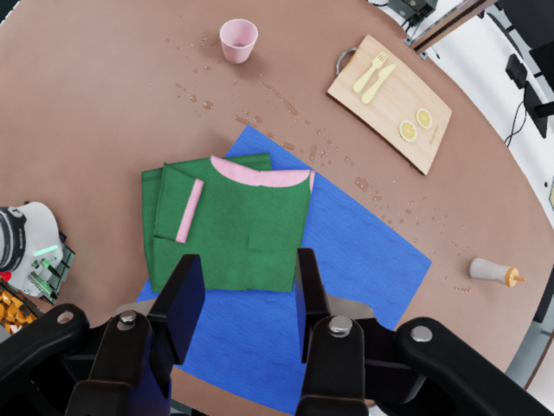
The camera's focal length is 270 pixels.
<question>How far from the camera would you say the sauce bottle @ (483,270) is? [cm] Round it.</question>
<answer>The sauce bottle @ (483,270) is at a depth of 63 cm.</answer>
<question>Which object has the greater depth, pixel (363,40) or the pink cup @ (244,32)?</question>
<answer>Checking pixel (363,40) against the pink cup @ (244,32), the farther from the camera turns out to be pixel (363,40).</answer>
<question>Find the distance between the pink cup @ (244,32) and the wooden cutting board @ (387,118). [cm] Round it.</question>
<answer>The segment joining the pink cup @ (244,32) and the wooden cutting board @ (387,118) has a length of 39 cm.</answer>
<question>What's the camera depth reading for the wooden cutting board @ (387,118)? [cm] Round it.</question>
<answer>Along the camera's viewing axis, the wooden cutting board @ (387,118) is 60 cm out.</answer>
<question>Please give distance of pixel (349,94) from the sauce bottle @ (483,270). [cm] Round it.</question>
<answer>The sauce bottle @ (483,270) lies at a distance from pixel (349,94) of about 63 cm.</answer>
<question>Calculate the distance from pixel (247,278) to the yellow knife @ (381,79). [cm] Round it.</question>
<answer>The distance from pixel (247,278) to the yellow knife @ (381,79) is 56 cm.</answer>
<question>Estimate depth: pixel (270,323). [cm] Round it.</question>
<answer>The camera is separated from pixel (270,323) by 46 cm.</answer>
